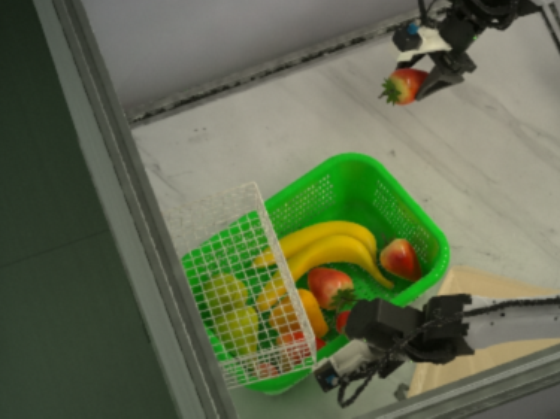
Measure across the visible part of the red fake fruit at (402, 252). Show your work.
Real size: about 5.3 cm
Edges: (392, 273), (408, 241)
Size in pixels = sqrt((408 - 392)^2 + (273 - 241)^2) = 36 px
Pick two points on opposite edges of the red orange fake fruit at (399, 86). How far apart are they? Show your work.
Real size: about 5.8 cm
Edges: (392, 102), (409, 68)
Size in pixels = sqrt((409 - 392)^2 + (102 - 68)^2) = 38 px
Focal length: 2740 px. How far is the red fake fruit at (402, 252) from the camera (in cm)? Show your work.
Depth = focal length * real size / size in pixels = 2740 * 5.3 / 36 = 403.4 cm
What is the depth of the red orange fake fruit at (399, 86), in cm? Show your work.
Depth = focal length * real size / size in pixels = 2740 * 5.8 / 38 = 418.2 cm
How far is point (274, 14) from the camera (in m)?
4.286
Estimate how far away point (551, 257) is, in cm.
411.8
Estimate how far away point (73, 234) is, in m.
5.074
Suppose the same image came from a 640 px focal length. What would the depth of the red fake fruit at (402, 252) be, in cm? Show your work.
Depth = focal length * real size / size in pixels = 640 * 5.3 / 36 = 94.2 cm
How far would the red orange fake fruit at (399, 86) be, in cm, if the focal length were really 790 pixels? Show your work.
Depth = focal length * real size / size in pixels = 790 * 5.8 / 38 = 120.6 cm
